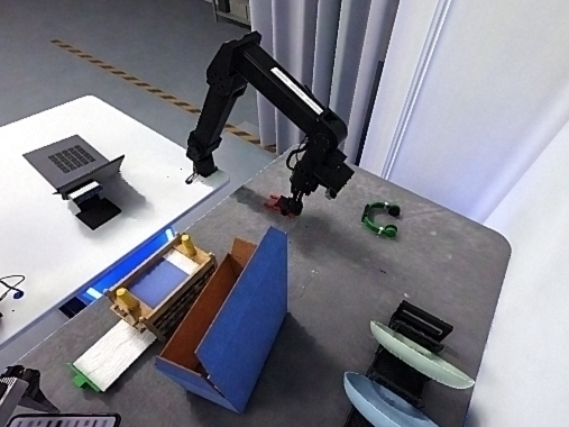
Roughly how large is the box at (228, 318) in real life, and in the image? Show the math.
Real size ≈ 27.4 cm
Edges: (195, 393), (270, 226)
Size in the image = sqrt((270 - 195)^2 + (393 - 226)^2) = 183 px
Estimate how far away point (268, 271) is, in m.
0.404
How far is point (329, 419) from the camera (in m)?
0.538
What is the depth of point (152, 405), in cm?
52.9
